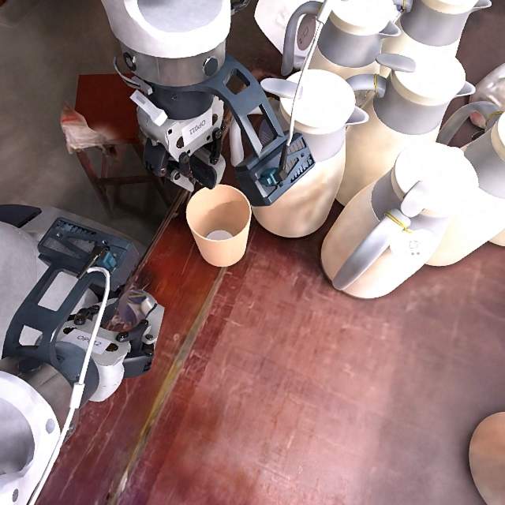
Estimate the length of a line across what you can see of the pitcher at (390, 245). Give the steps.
Physical size ~ 12.9 cm
Edges: (341, 212), (421, 267)
Size in pixels = sqrt((421 - 341)**2 + (267 - 212)**2) = 97 px
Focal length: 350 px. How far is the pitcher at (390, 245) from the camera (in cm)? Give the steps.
Depth = focal length * physical size / size in pixels = 350 * 12.9 / 97 = 46.5 cm
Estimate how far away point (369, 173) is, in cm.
53.8
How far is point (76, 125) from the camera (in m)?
0.97
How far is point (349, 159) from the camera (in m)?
0.55
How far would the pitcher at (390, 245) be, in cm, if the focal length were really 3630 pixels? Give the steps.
Depth = focal length * physical size / size in pixels = 3630 * 12.9 / 97 = 482.8 cm
